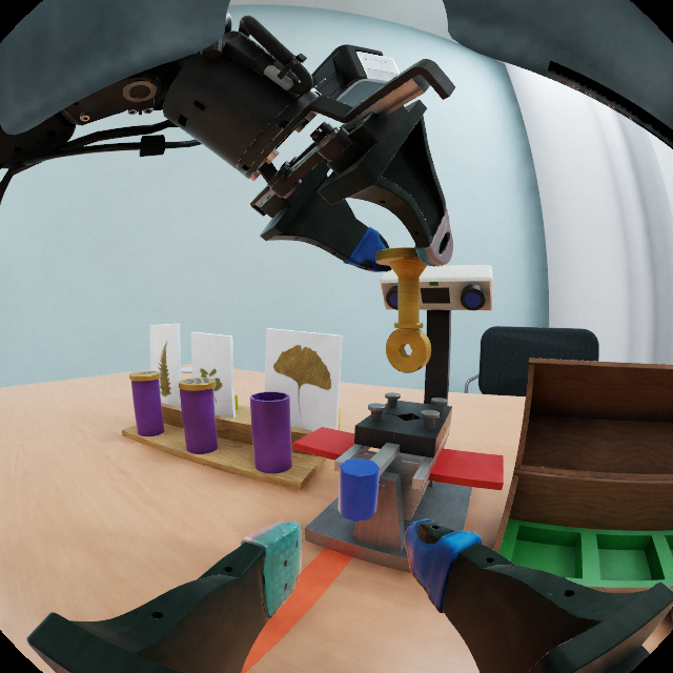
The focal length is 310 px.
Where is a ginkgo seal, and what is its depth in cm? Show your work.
Position in the image: (394, 348)
Endpoints: (400, 247), (414, 371)
Span in pixels = sqrt((414 - 400)^2 + (371 - 247)^2) = 125 px
True span ≈ 7.3 cm
Depth = focal length * true span / span in pixels = 310 * 7.3 / 125 = 18.1 cm
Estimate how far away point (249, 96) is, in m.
0.095
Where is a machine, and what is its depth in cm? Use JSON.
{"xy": [374, 521], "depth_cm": 15.2}
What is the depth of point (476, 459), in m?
0.158
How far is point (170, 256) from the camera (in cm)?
102.6
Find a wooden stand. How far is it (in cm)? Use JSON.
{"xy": [247, 451], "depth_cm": 29.9}
